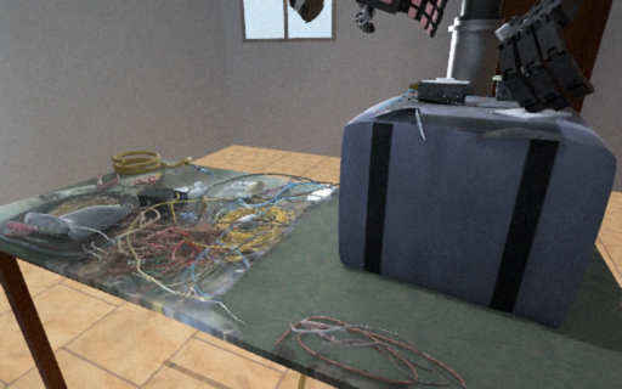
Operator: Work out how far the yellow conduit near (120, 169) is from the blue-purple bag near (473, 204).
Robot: 53.0 inches
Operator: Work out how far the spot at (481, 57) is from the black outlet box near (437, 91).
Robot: 17.6 inches
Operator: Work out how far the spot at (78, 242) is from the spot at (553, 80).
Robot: 41.9 inches
